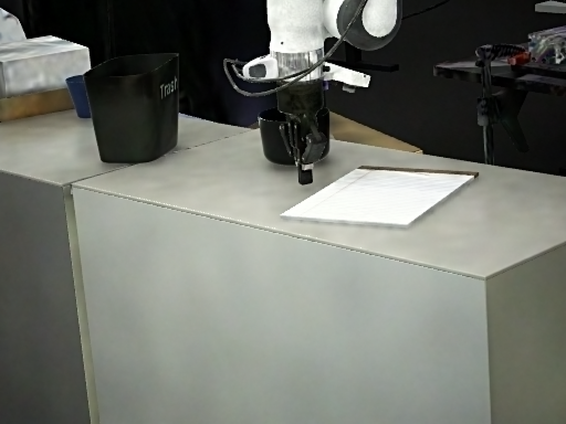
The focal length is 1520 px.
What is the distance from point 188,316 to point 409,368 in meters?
0.487

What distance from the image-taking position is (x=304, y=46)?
241.0 cm

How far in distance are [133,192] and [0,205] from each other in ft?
1.259

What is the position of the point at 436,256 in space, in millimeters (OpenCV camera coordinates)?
(215, 63, 2132)

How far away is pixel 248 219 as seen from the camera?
237.9cm

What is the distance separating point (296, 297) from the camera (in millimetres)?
2321

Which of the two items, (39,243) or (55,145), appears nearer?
(39,243)

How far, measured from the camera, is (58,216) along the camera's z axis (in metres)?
2.715

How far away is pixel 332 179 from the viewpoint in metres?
2.572

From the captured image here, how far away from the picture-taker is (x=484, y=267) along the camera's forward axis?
2.070m

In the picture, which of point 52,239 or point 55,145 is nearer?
point 52,239

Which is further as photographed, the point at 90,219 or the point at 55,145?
the point at 55,145

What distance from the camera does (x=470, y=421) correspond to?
2.123m

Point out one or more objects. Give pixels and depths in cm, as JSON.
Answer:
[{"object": "white notepad", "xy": [410, 187], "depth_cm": 246.4}, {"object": "black trash bin", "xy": [143, 95], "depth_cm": 272.1}]

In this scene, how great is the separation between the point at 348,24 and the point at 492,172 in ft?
1.241

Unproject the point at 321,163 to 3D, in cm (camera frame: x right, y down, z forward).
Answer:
(6.7, -8.5, 267.7)

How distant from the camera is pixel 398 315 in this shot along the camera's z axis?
217.2cm

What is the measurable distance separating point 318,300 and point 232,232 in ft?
0.649
